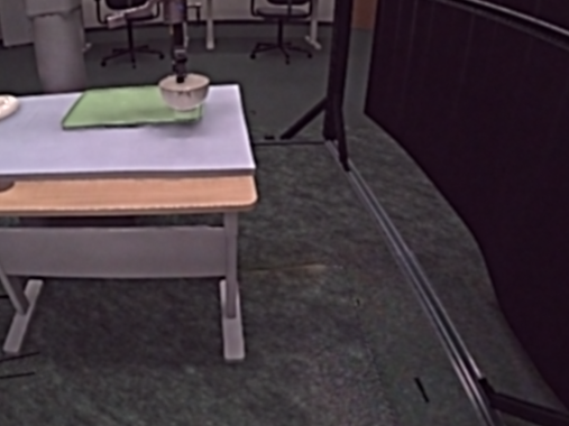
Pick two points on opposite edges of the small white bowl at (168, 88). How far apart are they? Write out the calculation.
True size ≈ 10.4 cm
Edge pixels: (160, 93), (207, 93)
Size in pixels = 207 - 160 = 47 px
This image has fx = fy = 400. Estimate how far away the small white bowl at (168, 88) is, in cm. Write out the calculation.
Depth = focal length × true size / size in pixels = 400 × 10.4 / 47 = 88.5 cm
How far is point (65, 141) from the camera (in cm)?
89.8
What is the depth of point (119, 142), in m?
0.891
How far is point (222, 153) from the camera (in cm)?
85.6
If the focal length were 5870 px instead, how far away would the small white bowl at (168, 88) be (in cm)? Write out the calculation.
Depth = focal length × true size / size in pixels = 5870 × 10.4 / 47 = 1298.9 cm
